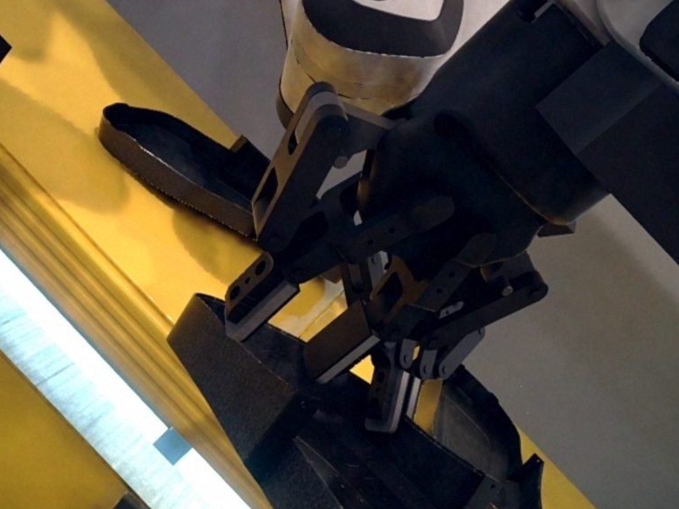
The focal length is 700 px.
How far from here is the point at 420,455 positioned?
0.40 meters

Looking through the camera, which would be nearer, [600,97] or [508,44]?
[600,97]

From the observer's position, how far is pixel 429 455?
0.39 meters

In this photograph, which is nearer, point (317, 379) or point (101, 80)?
point (317, 379)

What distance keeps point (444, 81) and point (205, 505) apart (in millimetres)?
1506

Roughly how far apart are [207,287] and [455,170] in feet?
1.23

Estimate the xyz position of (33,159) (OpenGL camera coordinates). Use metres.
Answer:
(-0.231, 0.072, -0.529)

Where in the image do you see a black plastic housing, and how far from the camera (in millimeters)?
[196,176], 725 millimeters

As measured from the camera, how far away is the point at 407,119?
247 millimetres

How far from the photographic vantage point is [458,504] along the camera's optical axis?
0.37 meters

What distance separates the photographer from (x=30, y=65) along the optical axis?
0.64 metres

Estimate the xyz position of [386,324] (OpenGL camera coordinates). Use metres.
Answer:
(0.020, -0.029, -0.293)

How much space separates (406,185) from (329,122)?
1.56 inches

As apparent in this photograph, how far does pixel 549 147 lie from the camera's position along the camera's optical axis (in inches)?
8.70

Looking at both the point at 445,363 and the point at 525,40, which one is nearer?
the point at 525,40

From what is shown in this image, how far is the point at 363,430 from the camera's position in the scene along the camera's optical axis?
0.43 meters

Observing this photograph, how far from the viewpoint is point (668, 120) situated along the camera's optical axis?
0.17 metres

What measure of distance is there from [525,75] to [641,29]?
0.125 ft
